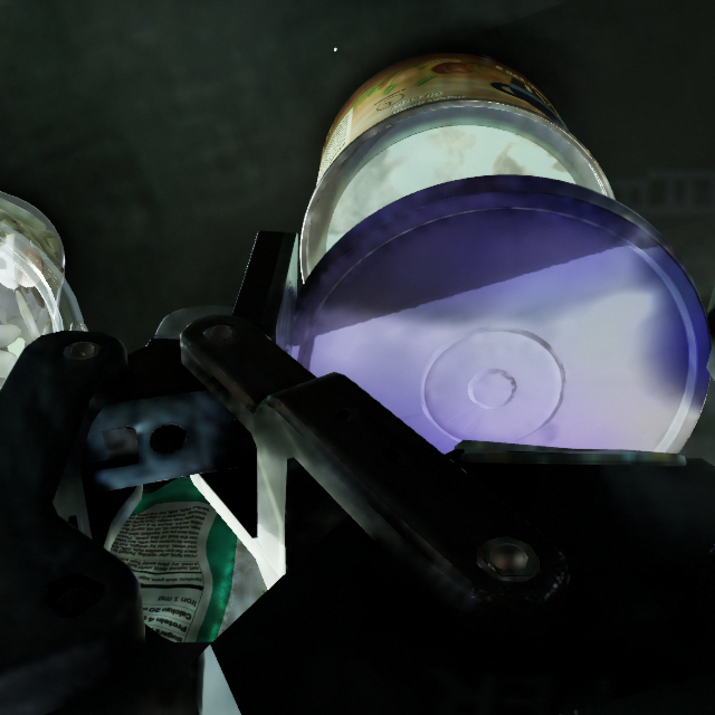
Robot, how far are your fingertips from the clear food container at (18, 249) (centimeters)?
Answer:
~12.9 centimetres
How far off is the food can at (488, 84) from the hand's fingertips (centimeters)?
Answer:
~7.2 centimetres
